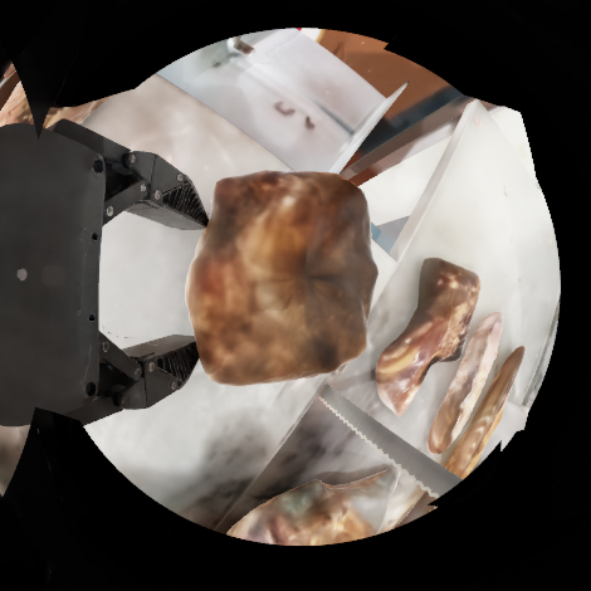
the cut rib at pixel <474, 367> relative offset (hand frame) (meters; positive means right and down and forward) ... [0.26, 0.09, 0.11]
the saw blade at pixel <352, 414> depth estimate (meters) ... 0.19
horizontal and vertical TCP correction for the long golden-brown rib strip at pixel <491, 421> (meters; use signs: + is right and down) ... [0.32, 0.19]
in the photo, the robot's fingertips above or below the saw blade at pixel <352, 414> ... above
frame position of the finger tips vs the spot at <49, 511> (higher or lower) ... higher
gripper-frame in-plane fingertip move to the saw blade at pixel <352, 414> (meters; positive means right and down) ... [0.11, 0.10]
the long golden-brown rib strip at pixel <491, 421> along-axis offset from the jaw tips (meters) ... 0.14
